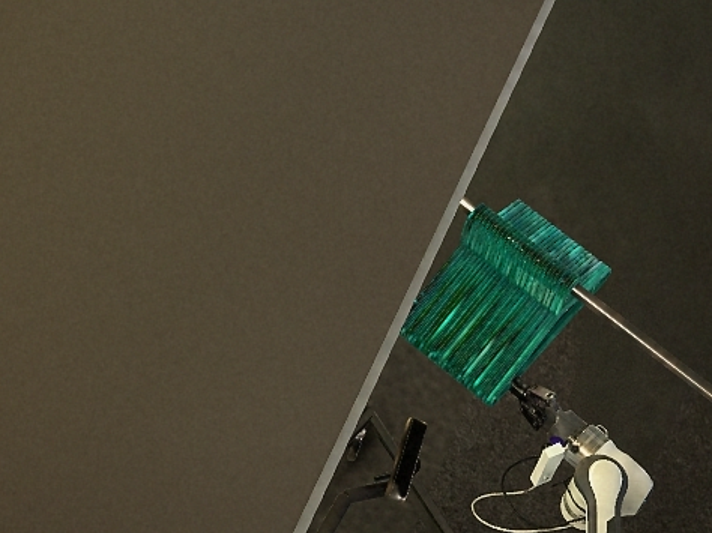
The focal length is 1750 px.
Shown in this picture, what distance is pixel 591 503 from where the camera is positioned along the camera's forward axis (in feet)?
10.652

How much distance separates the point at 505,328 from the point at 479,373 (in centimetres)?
10.3

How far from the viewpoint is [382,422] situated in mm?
4792

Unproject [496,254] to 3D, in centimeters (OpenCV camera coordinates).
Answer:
(27.4, -2.3, 342.0)

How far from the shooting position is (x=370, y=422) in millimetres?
4799

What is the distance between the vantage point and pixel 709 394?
3.278 meters

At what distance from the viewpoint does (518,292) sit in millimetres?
3469

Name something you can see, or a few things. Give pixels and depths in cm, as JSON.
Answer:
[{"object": "teal hanger", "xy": [500, 392], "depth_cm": 346.9}]

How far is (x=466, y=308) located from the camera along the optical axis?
11.395 feet

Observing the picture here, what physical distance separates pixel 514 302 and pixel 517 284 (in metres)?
0.045

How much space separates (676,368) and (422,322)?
51.1cm

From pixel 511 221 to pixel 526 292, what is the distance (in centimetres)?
22.0

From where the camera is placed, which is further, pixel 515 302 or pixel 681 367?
pixel 515 302

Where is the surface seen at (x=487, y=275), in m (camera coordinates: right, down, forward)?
(0.261, 0.018, 3.485)

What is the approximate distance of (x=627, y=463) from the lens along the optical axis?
3384mm

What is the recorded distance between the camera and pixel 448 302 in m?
3.482

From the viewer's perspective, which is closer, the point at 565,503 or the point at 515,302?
the point at 565,503
